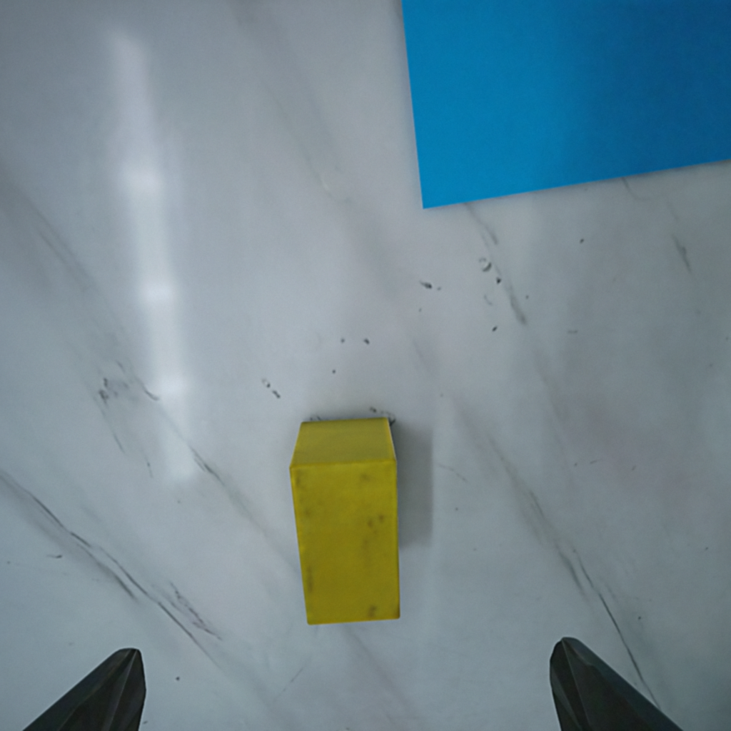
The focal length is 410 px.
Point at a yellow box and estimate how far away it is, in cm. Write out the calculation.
Position in the image: (348, 541)
Endpoints: (340, 419), (351, 622)
Size in the image = sqrt((351 - 340)**2 + (622 - 419)**2) = 203 px
True size ~ 6.3 cm
Depth = focal length * true size / size in the image = 410 * 6.3 / 203 = 12.7 cm
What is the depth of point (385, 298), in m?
0.13
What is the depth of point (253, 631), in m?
0.17
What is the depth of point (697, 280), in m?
0.13
